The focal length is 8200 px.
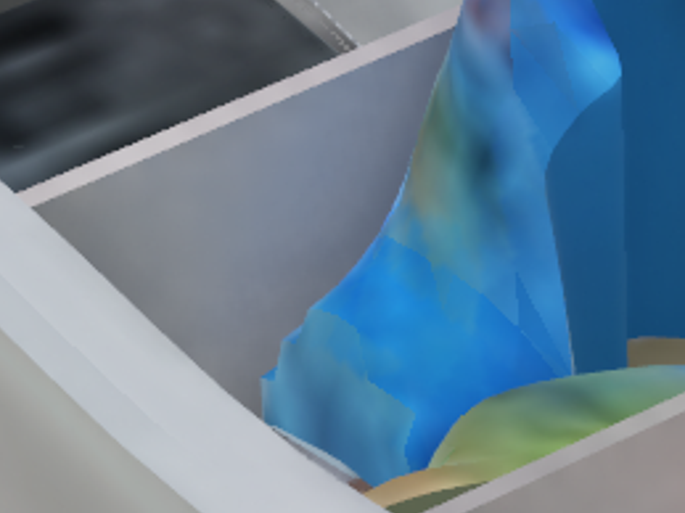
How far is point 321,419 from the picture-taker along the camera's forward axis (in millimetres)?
565

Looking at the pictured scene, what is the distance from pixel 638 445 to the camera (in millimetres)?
541

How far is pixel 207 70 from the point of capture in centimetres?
61.0

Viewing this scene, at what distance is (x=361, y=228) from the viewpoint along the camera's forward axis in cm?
58.5

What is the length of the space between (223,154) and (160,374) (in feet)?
0.11

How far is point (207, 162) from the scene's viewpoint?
1.871 ft

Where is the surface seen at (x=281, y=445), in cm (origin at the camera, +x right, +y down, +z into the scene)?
(-0.4, 1.2, 53.3)

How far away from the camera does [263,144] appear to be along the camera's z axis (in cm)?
57.3

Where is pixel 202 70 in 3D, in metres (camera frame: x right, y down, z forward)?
(-0.010, -0.014, 0.610)

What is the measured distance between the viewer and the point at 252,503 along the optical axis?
52.7 centimetres

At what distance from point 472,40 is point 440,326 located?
0.78 inches

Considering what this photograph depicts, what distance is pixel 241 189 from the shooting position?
57.4cm

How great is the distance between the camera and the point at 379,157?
1.906ft

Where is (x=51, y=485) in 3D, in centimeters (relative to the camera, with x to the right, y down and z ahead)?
(-1.9, 1.5, 54.7)
